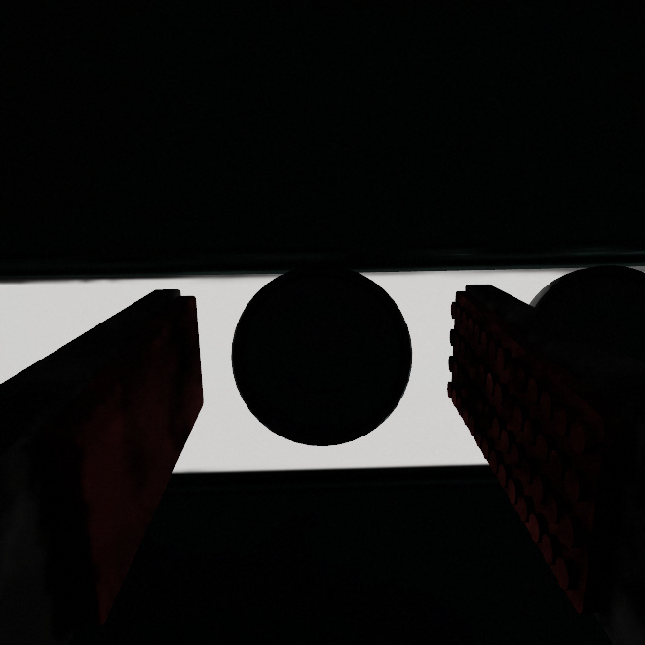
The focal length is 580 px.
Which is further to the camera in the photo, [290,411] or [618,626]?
[290,411]

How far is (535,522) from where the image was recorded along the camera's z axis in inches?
2.61

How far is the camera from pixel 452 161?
0.128m

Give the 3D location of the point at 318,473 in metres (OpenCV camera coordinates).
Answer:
(-0.001, 0.033, 0.126)

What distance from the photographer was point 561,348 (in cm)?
6.9

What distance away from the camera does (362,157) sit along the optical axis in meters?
0.128

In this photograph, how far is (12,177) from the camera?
0.416 ft

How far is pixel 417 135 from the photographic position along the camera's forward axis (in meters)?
0.128

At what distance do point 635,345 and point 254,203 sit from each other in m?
0.085

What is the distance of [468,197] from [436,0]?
4.4 cm

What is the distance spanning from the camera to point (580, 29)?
129 millimetres

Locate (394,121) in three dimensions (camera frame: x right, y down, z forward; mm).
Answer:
(16, -44, 128)

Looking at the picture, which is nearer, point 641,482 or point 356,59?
point 641,482

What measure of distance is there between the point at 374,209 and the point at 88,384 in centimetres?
8.1

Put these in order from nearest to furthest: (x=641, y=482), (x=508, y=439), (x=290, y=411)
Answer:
(x=641, y=482)
(x=508, y=439)
(x=290, y=411)

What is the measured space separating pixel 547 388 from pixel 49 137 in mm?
115

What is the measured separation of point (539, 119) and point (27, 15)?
115 mm

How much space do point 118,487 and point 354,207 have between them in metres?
0.084

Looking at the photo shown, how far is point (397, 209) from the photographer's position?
128 mm

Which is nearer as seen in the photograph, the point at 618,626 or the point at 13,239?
the point at 618,626

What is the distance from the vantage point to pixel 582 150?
12.9 cm

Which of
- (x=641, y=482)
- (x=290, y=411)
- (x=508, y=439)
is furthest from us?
(x=290, y=411)

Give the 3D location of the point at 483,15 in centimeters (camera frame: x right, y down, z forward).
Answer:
(3.6, -6.8, 12.8)
